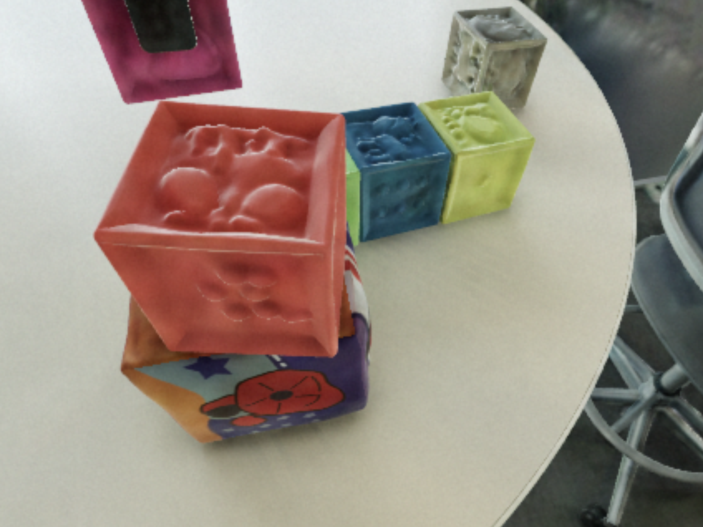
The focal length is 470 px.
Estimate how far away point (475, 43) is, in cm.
35.0
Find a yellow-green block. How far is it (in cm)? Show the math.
Position in the image: (503, 140)
Edge pixels: (471, 94), (493, 211)
Size in the image = √((493 − 471)² + (211 − 94)²) = 119 px
Physical size ≈ 7.5 cm
Depth = focal length × physical size ÷ size in the image = 470 × 7.5 ÷ 119 = 29.6 cm
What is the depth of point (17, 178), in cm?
29.7
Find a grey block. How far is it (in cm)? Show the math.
Position in the image: (471, 62)
Edge pixels: (448, 42), (538, 65)
Size in the image = √((538 − 448)² + (65 − 42)²) = 93 px
Physical size ≈ 7.5 cm
Depth = focal length × physical size ÷ size in the image = 470 × 7.5 ÷ 93 = 37.9 cm
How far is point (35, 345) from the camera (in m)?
0.234
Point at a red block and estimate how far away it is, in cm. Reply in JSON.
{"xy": [213, 189], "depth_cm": 12.1}
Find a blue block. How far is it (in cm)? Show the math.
Position in the image: (405, 194)
Edge pixels: (391, 104), (409, 230)
Size in the image = √((409 − 391)² + (230 − 104)²) = 127 px
Physical size ≈ 7.5 cm
Depth = focal length × physical size ÷ size in the image = 470 × 7.5 ÷ 127 = 27.8 cm
